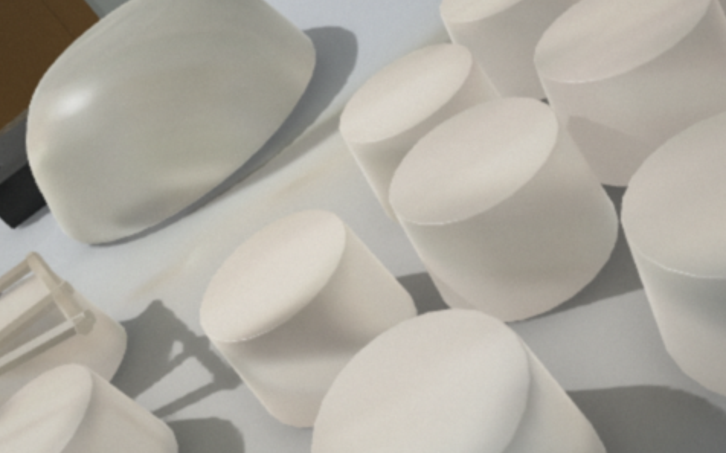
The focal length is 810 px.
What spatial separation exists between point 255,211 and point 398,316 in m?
0.122

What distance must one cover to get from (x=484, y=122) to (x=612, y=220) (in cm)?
4.1

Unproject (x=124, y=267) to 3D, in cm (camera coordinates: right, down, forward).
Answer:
(-10.2, 1.8, 34.7)

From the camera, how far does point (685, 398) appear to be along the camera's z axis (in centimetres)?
16.4

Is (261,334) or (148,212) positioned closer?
(261,334)

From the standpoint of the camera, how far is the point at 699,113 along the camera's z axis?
0.200 meters

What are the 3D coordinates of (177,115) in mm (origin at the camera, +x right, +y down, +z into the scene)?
(-78, -47, 341)

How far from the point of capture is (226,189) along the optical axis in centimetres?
34.8

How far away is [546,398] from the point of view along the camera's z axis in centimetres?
14.5

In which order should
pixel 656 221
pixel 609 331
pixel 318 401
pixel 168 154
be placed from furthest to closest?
pixel 168 154 → pixel 318 401 → pixel 609 331 → pixel 656 221

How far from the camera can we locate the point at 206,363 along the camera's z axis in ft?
0.859

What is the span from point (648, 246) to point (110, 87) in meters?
0.259

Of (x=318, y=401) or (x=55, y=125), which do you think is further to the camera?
(x=55, y=125)

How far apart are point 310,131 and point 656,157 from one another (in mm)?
199

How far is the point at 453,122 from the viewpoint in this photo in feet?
0.718

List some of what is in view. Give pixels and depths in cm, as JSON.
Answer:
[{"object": "glossy off-white dome", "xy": [189, 95], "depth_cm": 34.2}, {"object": "upturned cup", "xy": [536, 197], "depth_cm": 18.5}]

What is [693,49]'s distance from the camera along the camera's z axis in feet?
0.635

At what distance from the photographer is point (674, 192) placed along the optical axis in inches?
6.16
